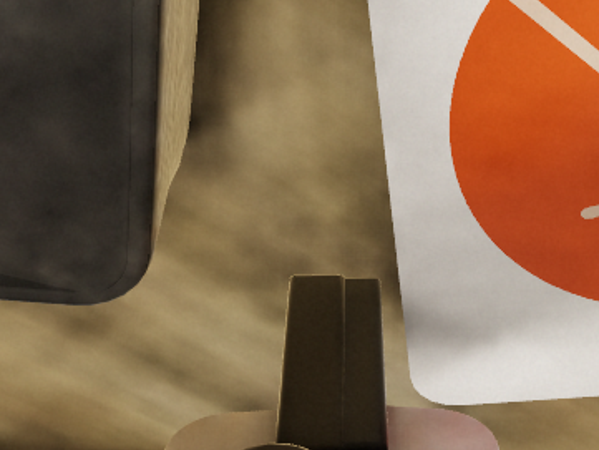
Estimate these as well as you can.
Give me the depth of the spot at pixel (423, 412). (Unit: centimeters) 10.8 cm
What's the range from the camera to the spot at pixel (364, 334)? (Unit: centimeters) 11.8 cm
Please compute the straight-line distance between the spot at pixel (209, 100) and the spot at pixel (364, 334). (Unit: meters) 0.036 m
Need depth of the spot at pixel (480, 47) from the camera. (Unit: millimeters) 105 mm
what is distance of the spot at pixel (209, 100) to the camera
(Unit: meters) 0.128 m
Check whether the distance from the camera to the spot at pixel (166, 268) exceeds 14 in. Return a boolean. False
